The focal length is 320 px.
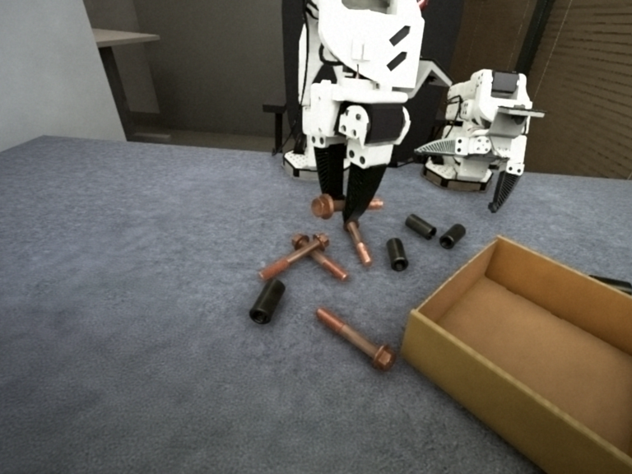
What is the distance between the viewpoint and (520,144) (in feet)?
1.196

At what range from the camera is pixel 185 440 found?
0.643ft

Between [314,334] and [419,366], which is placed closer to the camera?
[419,366]

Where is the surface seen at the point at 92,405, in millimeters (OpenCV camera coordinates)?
(-133, 103, 215)

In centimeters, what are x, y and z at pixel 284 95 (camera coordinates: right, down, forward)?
(-10.7, -53.0, 122.6)

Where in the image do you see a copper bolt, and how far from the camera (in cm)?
(322, 204), 23.8 cm

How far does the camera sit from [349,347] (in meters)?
0.245

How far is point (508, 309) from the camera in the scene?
0.272 m

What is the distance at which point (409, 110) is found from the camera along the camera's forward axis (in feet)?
3.100

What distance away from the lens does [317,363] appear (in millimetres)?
235

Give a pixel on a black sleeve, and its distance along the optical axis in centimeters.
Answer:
[269,300], 26.2 centimeters

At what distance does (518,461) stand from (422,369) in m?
0.073

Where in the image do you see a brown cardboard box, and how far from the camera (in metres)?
[570, 333], 0.248 metres

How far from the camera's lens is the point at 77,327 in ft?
0.870

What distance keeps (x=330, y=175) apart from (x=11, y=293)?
0.275 metres

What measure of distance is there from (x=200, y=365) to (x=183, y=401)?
0.084 ft

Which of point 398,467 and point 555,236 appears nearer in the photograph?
point 398,467

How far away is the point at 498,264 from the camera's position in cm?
29.2

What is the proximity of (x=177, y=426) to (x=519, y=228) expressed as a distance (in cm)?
41.8

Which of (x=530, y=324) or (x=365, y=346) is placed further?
(x=530, y=324)
